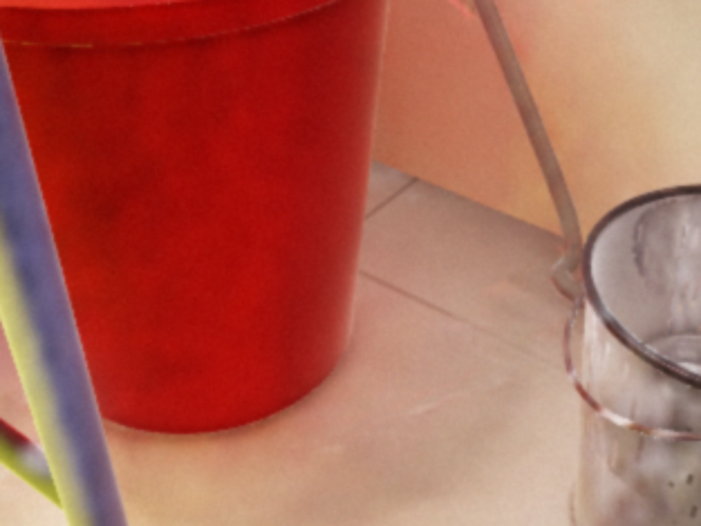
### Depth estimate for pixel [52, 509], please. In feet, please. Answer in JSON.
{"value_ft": 3.1}

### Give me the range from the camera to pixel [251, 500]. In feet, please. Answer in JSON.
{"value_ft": 3.2}

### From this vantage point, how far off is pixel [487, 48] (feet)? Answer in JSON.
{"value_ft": 4.0}

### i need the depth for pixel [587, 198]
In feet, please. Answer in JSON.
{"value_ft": 4.0}

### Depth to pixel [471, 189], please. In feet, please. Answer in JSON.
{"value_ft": 4.4}

